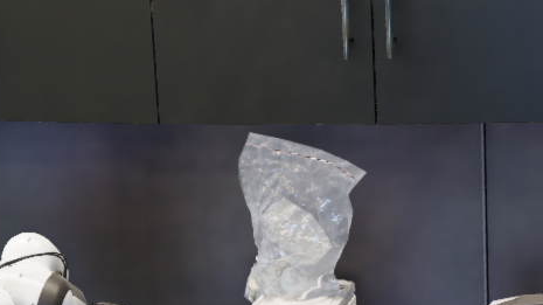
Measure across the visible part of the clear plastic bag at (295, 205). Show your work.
Physical size: about 31.9 cm
Endpoints: (282, 297), (305, 144)
Size in pixels = sqrt((305 - 282)^2 + (297 - 144)^2) = 155 px
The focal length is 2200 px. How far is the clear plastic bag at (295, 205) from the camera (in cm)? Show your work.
Depth = focal length * physical size / size in pixels = 2200 * 31.9 / 155 = 452.8 cm
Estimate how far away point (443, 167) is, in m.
4.524
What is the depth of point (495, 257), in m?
4.547
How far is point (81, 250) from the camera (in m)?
4.853
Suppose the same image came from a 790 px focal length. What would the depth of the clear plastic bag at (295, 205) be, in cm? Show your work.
Depth = focal length * physical size / size in pixels = 790 * 31.9 / 155 = 162.6 cm
